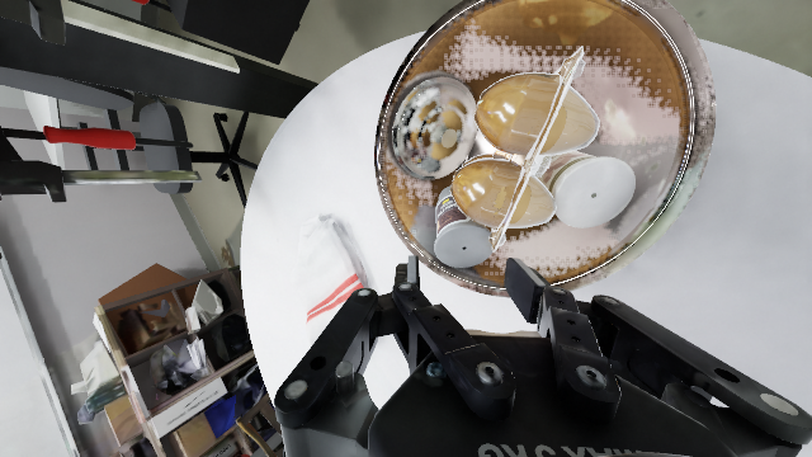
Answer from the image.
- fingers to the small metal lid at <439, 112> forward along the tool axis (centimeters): 7.2
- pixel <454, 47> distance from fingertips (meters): 0.159
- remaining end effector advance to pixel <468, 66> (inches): 3.1
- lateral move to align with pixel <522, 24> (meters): right: 0.041
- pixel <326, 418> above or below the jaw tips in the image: below
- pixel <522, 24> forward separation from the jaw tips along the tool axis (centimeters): 4.5
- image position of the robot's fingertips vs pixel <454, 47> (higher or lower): lower
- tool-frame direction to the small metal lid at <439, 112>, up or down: up
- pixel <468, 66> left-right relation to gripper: right
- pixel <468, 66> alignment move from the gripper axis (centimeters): right: 1.5; up: 13.9
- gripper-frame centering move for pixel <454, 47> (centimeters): right: 0.1; up: 14.6
